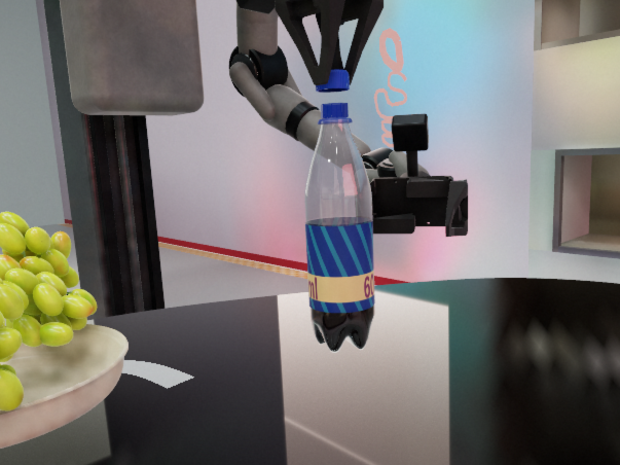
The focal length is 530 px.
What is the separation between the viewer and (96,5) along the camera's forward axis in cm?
65.9

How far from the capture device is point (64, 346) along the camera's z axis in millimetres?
510

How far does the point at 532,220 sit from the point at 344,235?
54.94 inches

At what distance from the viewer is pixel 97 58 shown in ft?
2.19

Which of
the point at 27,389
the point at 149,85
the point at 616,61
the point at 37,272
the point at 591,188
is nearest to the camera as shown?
the point at 27,389

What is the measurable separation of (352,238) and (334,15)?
187 mm

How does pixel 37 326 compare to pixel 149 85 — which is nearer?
pixel 37 326

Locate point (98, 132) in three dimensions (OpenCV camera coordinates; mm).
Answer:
(-311, -147, 785)

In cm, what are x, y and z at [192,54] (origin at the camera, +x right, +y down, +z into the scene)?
(-16.5, -25.1, 75.6)

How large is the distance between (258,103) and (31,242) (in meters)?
0.49

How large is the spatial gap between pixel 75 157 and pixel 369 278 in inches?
21.85

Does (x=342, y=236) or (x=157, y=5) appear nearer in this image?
(x=342, y=236)

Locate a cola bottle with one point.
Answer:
(344, 170)

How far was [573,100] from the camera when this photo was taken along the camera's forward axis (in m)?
1.56

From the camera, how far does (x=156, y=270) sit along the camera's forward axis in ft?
2.84

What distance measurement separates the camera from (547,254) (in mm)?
1672

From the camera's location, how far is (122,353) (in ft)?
1.41

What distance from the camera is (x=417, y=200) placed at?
2.206ft
